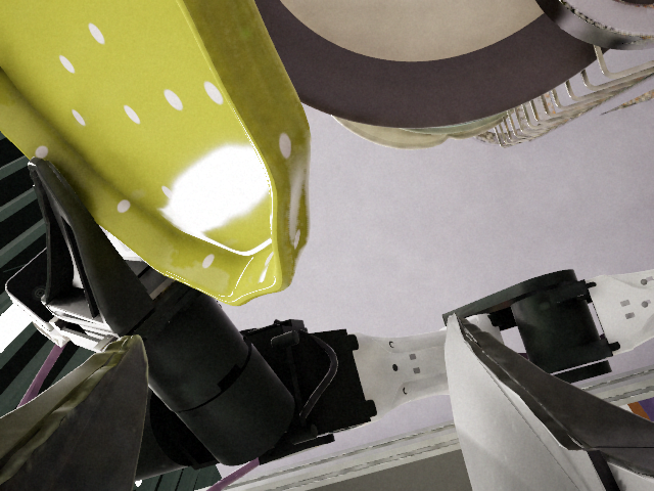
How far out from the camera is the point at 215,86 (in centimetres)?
18.0

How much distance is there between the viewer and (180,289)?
1.031ft

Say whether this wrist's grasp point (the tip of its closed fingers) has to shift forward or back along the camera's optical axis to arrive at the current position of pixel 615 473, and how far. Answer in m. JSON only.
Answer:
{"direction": "back", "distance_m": 0.064}

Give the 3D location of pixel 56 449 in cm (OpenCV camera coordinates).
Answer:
(-4.0, 3.0, 9.9)

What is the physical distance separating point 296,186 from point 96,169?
0.504ft

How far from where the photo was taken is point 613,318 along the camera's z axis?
1.760 ft

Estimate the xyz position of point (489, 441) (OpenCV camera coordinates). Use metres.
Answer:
(0.029, 0.035, 0.119)

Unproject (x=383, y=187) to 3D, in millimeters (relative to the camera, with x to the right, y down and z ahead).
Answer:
(70, -72, 827)

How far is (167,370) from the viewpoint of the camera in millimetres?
343

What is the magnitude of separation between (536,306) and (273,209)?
0.440m

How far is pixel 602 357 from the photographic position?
0.533 metres

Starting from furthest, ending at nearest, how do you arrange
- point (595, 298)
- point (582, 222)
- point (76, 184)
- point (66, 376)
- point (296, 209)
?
point (582, 222) > point (595, 298) > point (76, 184) > point (296, 209) > point (66, 376)

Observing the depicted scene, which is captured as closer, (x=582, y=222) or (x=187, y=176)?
(x=187, y=176)

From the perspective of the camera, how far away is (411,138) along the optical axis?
54.6 cm

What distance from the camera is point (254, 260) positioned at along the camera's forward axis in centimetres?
23.5

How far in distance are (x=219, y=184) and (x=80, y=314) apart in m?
0.143

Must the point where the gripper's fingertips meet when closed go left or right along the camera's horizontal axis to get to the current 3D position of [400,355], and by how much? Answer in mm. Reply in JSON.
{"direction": "right", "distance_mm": 61}

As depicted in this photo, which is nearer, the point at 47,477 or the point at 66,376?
the point at 47,477

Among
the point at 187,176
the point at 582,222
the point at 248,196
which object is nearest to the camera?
the point at 248,196

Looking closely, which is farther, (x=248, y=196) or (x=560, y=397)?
(x=248, y=196)

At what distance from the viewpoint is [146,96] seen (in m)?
0.212

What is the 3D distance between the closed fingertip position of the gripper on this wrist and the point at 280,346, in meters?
0.284

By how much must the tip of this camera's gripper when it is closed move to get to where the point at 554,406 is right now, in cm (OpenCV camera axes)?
(4.0, 0.7, -4.3)

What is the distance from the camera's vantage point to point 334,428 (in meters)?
0.430

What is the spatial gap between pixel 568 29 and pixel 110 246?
20.2cm

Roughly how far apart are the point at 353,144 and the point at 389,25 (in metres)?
0.514

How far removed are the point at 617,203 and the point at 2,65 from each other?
2.427 feet
